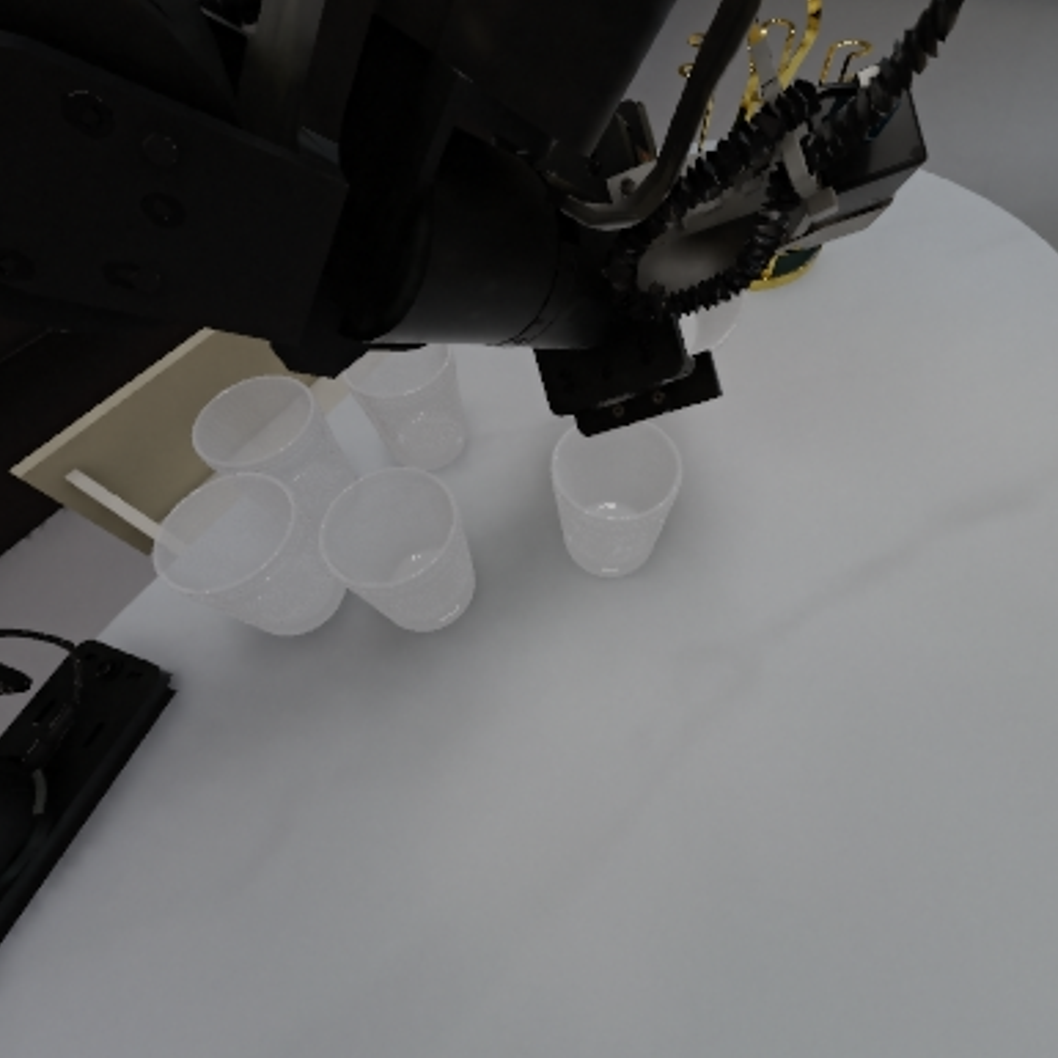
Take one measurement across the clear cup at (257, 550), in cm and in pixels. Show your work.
Actual size ≈ 7.7 cm
Opposite edges: (226, 612), (288, 489)
Apparent size = sqrt((288 - 226)^2 + (612 - 489)^2) = 138 px
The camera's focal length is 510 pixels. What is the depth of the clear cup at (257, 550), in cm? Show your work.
Depth = focal length * actual size / apparent size = 510 * 7.7 / 138 = 28.5 cm
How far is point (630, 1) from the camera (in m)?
0.099
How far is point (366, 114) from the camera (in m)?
0.107
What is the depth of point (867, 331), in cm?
50.6
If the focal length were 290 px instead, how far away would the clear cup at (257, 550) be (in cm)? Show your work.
Depth = focal length * actual size / apparent size = 290 * 7.7 / 138 = 16.2 cm
